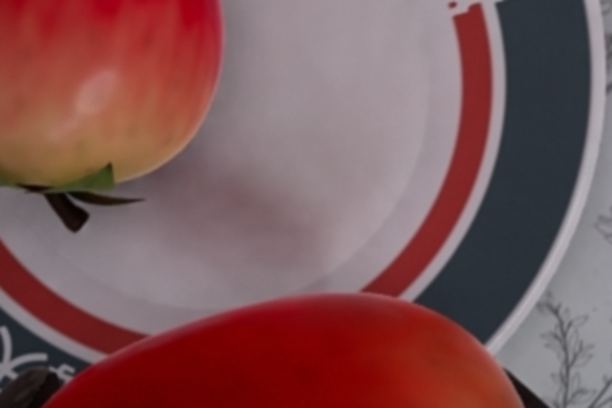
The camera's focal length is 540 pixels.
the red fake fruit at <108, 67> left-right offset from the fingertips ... 2.4 cm to the left.
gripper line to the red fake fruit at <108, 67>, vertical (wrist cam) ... 5.3 cm up.
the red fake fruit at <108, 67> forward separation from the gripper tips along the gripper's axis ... 1.6 cm.
